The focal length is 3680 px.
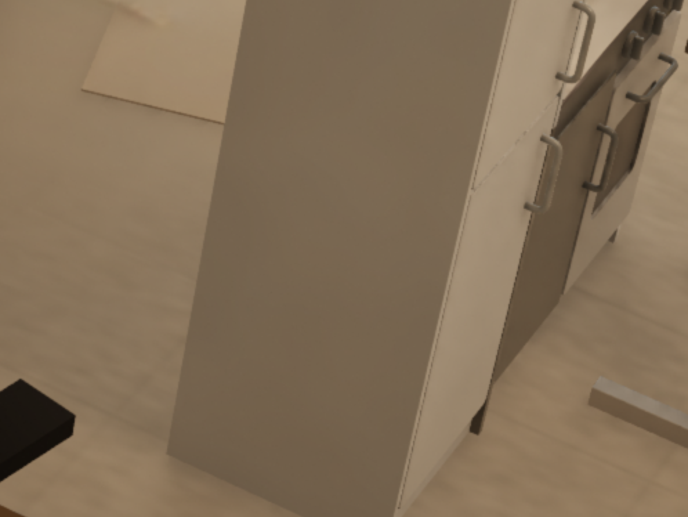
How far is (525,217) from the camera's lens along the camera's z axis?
4484mm

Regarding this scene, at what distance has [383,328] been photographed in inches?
170.67

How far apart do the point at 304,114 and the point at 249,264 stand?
0.24 m

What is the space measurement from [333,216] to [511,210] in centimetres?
24.5

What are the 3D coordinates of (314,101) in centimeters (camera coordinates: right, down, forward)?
(-3.4, -17.9, 421.2)

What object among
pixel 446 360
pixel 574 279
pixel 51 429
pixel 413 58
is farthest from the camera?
pixel 574 279

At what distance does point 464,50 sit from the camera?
4081 millimetres

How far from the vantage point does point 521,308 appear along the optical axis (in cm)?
468.4

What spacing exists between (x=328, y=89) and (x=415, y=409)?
427 millimetres

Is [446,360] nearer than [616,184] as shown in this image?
Yes

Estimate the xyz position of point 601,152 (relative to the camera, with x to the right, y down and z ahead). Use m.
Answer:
(0.332, -0.136, 4.746)

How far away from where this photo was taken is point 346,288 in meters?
4.33

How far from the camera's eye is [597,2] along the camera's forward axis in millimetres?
4649

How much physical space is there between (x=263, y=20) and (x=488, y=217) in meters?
0.37

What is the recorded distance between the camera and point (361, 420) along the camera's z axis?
4423 millimetres

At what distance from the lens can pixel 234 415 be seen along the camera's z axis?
4512 millimetres

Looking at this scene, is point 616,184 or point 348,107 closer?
point 348,107

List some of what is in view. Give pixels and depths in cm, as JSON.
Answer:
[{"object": "refrigerator door", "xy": [527, 94], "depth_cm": 424.7}, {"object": "fridge door", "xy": [471, 300], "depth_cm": 440.1}]
